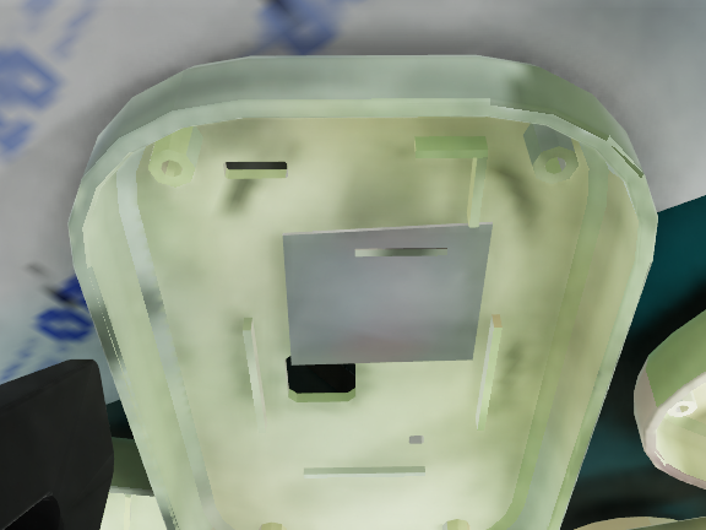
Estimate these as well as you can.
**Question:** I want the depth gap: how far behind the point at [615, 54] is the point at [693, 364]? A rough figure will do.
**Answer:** 3 centimeters.

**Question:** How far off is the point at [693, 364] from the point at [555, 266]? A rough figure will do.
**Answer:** 3 centimeters.

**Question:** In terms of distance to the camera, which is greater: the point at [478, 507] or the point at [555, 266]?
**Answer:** The point at [478, 507].

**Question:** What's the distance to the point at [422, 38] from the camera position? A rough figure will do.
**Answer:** 7 centimeters.

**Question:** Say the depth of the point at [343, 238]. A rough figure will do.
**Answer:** 9 centimeters.

